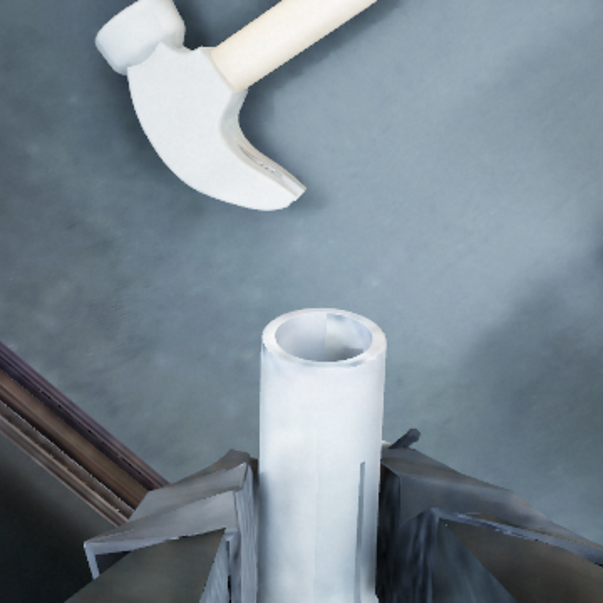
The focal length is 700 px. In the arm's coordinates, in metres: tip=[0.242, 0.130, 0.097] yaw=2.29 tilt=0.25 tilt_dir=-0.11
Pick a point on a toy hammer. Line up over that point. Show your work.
Toy hammer: at (190, 97)
Going straight down, the gripper lands at: (365, 215)
Error right in the image ≈ -0.052 m
Error up in the image ≈ 0.040 m
Image right, in the arm's axes = (cos(yaw), sin(yaw)) = (cos(2.29), sin(2.29)) = (-0.659, 0.752)
Image up, in the arm's axes = (-sin(yaw), cos(yaw)) = (-0.752, -0.659)
Move = error right × image right + error up × image up = -0.052 × (-0.659, 0.752) + 0.040 × (-0.752, -0.659) = (0.004, -0.065) m
New position = tip + move = (0.242, 0.130) + (0.004, -0.065) = (0.246, 0.065) m
Length of the move = √(0.004² + (-0.065)²) = 0.065 m
Lined up before the move (within 0.02 m)? 0.065 ≥ 0.02, so no
